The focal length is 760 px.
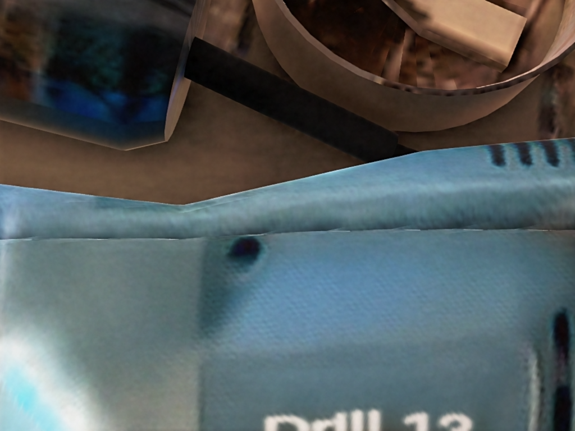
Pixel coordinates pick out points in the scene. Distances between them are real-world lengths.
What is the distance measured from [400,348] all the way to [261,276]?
0.038 m

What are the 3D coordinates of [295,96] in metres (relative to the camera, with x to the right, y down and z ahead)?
(0.002, -0.034, 0.219)

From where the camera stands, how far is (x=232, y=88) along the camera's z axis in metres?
0.216

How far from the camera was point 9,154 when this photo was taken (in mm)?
241

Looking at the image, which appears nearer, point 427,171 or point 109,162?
point 427,171

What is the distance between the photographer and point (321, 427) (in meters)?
0.183

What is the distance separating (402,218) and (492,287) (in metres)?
0.028

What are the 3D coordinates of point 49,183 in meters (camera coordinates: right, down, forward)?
(-0.076, -0.010, 0.240)

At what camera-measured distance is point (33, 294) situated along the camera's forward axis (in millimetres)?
186

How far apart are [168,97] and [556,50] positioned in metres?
0.122

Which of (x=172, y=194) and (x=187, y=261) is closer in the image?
(x=187, y=261)

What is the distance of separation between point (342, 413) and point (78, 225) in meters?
0.081

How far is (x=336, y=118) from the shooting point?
221mm

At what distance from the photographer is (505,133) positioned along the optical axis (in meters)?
0.254

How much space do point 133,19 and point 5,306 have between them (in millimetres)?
78

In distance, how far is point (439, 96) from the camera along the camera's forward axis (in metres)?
0.213

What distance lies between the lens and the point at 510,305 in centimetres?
18.9

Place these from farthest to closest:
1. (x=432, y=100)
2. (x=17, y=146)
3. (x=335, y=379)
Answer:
(x=17, y=146) > (x=432, y=100) > (x=335, y=379)

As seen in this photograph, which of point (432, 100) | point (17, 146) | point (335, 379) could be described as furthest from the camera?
point (17, 146)

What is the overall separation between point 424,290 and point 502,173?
0.037 m

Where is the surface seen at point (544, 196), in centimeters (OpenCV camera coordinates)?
(6.6, -0.5, 19.6)

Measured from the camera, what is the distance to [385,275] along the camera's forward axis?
0.188 metres
